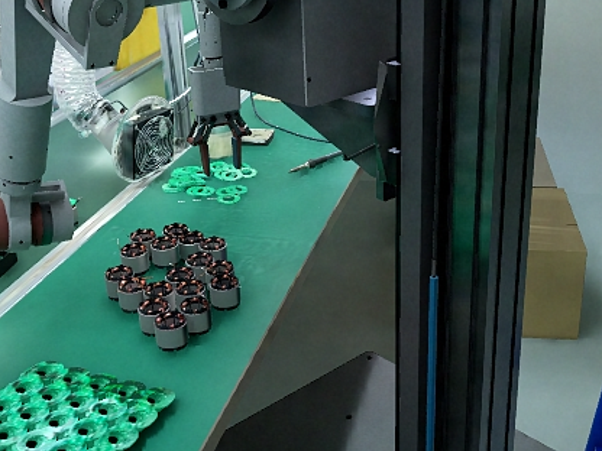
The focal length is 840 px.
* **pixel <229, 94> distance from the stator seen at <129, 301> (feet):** 1.5
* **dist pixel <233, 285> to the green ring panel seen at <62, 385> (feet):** 0.9
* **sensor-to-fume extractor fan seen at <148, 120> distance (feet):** 5.4
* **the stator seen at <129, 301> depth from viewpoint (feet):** 4.0
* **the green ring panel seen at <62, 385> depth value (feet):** 3.5
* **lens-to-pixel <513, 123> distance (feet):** 3.1
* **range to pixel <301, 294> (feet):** 9.1
